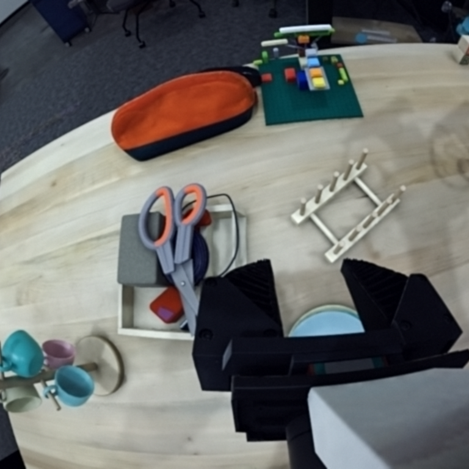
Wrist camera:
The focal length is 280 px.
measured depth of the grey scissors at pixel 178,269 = 0.309 m.
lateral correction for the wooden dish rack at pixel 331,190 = 0.066 m to the right.
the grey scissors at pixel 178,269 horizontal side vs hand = Left.
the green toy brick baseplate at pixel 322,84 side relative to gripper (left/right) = Right.
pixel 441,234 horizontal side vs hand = Right.
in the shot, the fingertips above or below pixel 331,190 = Below.
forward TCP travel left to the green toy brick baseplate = 0.248 m.
